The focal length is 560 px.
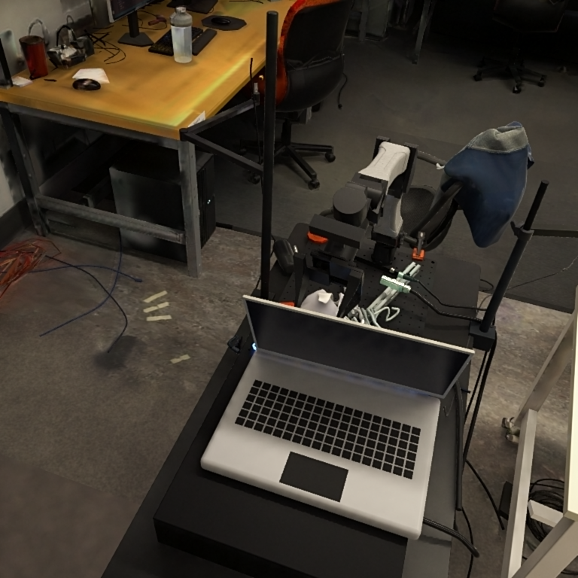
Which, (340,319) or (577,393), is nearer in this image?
(340,319)

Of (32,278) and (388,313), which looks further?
(32,278)

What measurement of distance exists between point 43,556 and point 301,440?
1.12 metres

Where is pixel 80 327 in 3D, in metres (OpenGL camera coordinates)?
(-0.884, -0.165, -2.367)

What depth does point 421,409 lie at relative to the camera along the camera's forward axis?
3.620 feet

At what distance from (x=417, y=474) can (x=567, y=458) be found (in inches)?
16.84

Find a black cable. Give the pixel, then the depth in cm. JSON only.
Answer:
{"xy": [457, 316], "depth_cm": 142.5}

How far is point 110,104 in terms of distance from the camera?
2.25 m

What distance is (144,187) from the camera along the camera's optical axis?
248.1 cm

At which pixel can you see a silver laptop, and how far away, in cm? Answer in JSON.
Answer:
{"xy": [286, 423], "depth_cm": 106.3}

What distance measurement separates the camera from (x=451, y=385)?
3.446 feet

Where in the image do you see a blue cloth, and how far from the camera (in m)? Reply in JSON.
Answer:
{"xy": [484, 205], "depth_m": 1.697}

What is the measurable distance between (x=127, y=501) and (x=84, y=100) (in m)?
1.55

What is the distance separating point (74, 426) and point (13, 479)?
252 mm

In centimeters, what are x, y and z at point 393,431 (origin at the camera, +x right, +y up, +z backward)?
(20.0, -27.1, -106.1)

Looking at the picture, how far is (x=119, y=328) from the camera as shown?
7.798 feet

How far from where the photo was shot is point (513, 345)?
2439 mm

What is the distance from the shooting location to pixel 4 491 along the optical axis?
1820 mm

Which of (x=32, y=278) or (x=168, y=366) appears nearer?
(x=168, y=366)

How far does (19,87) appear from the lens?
2.31 metres
